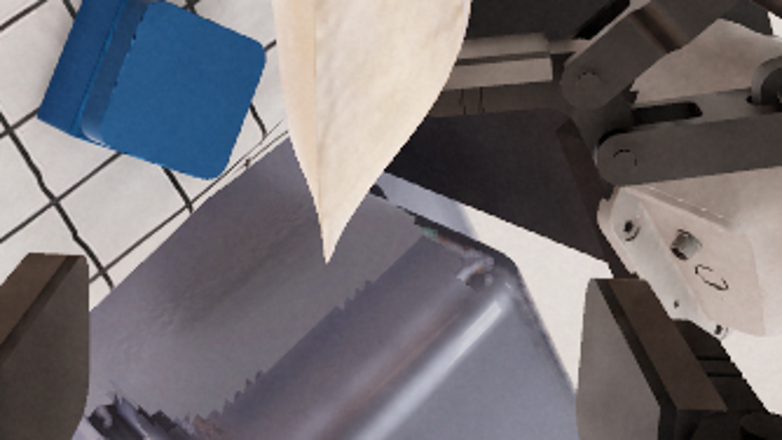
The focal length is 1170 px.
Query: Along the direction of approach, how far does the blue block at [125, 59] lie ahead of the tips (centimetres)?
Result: The blue block at [125, 59] is 29.8 cm ahead.
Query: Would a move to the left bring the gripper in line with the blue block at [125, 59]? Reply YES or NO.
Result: YES
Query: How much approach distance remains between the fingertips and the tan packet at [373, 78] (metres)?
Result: About 0.046 m, forward only.
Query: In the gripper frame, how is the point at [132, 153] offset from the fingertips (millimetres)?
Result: In the tool frame, the offset from the fingertips to the point at [132, 153] is 89 mm left, 59 mm down and 298 mm forward.
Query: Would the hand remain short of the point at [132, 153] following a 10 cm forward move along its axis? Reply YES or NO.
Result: YES
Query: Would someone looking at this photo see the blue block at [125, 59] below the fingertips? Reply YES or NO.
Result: NO.
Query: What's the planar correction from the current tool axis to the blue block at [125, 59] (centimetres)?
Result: It's 9.0 cm left and 2.2 cm down in the gripper's frame.
